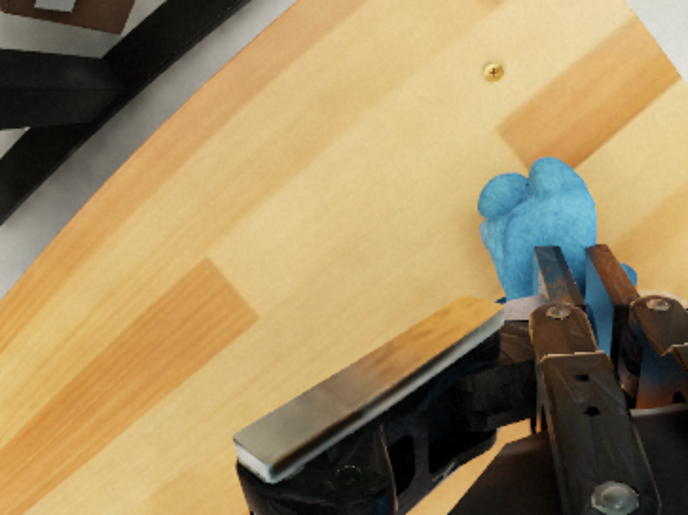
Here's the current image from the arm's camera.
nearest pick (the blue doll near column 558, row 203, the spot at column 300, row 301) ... the blue doll near column 558, row 203
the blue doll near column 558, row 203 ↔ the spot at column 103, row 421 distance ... 206 mm
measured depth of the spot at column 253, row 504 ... 87 mm
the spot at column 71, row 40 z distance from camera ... 799 mm
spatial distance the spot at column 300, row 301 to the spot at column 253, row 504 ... 140 mm
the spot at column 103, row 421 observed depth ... 252 mm
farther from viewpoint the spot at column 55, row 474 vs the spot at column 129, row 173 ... the spot at column 55, row 474
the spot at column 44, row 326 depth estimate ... 244 mm
